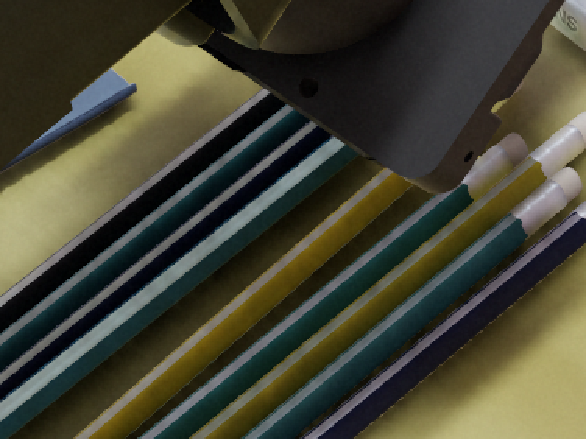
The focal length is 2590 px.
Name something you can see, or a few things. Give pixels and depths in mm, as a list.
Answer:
- teal striped pencil (211, 259): 549 mm
- yellow pencil (290, 273): 546 mm

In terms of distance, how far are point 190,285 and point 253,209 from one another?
0.022m

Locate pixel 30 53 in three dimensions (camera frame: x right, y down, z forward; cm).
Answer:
(-4.0, -2.5, 39.6)

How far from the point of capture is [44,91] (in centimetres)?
40.4

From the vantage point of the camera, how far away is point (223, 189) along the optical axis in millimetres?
565

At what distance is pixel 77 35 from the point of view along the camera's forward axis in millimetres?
402

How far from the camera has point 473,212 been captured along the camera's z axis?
55.3 centimetres

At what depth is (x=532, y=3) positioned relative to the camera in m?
0.468

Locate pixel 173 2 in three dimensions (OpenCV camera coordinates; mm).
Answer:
(-19, -35, 417)

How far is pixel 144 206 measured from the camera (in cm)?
56.1

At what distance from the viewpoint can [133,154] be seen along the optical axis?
578 mm

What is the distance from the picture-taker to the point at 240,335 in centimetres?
54.0
